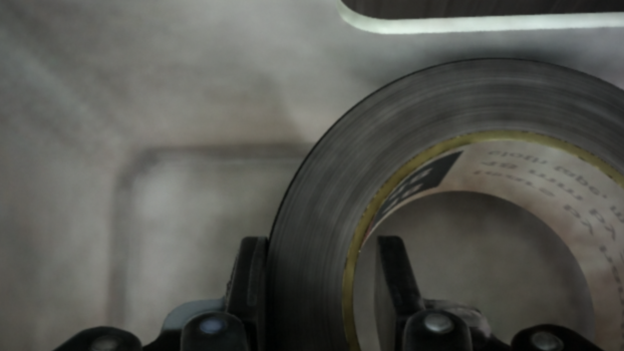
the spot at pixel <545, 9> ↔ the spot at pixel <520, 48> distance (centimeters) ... 47.6
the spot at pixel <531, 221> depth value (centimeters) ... 24.7
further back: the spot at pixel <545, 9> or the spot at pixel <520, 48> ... spot at pixel <545, 9>
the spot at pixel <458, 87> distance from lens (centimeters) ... 17.0
